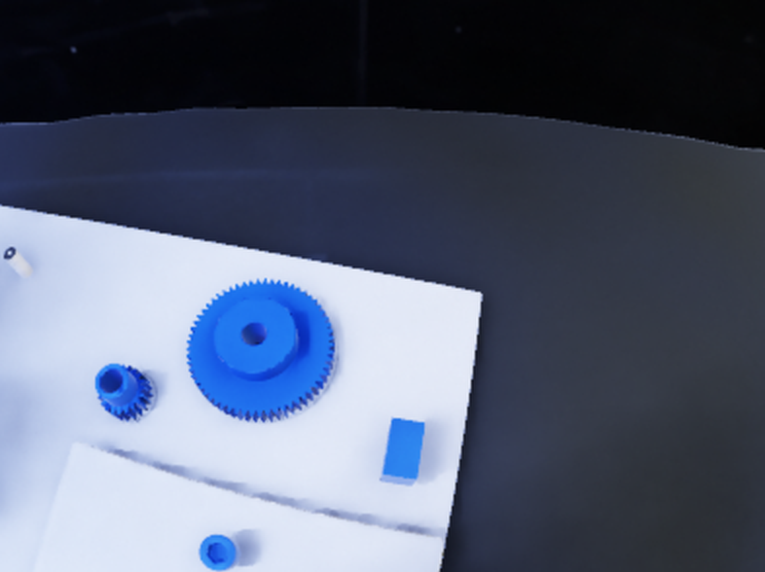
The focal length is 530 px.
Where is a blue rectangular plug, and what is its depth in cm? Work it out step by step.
Position in the image: (401, 456)
Edges: (398, 484), (408, 420)
Span in pixels = √((408 - 398)² + (484 - 420)²) = 65 px
Actual span ≈ 2.3 cm
Distance from the camera = focal length · actual span / span in pixels = 530 · 2.3 / 65 = 18.8 cm
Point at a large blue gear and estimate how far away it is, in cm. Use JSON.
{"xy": [263, 370], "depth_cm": 19.8}
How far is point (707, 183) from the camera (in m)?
0.28
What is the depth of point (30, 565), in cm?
17.3
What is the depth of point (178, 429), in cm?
20.6
